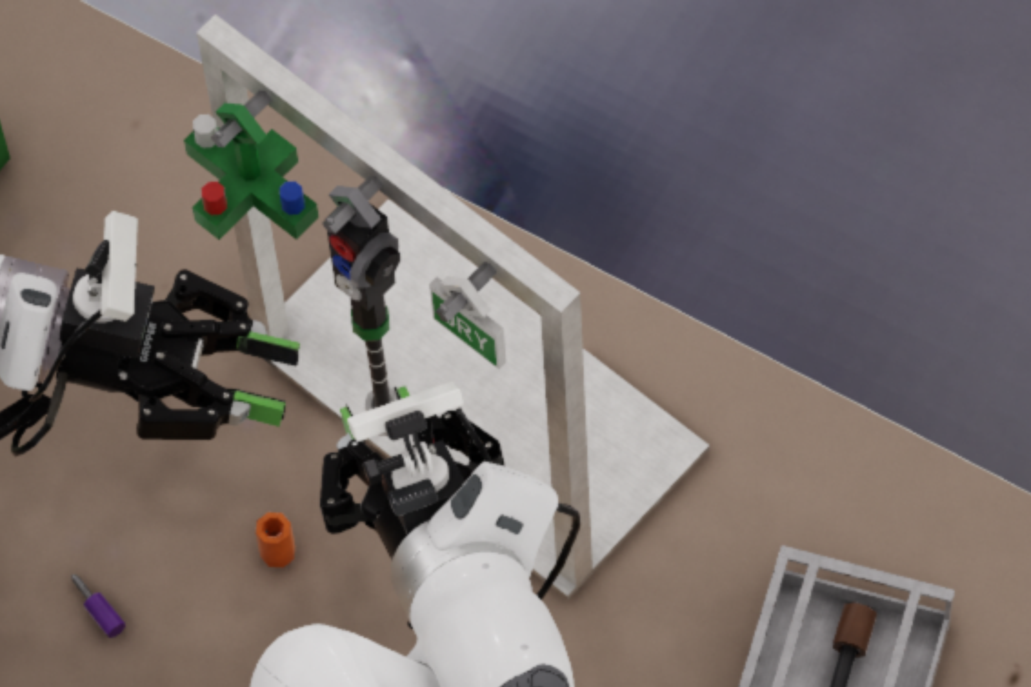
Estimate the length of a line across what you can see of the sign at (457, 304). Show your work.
Actual size ~ 6.6 cm
Edge pixels: (430, 283), (505, 341)
Apparent size = sqrt((505 - 430)**2 + (341 - 283)**2) = 95 px
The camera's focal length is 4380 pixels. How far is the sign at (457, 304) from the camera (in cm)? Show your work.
Distance = focal length * actual size / apparent size = 4380 * 6.6 / 95 = 304.3 cm
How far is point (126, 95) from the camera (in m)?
3.597
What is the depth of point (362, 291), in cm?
310.3
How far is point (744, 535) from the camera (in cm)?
341.6
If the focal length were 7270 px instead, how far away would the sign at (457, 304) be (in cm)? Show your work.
Distance = focal length * actual size / apparent size = 7270 * 6.6 / 95 = 505.1 cm
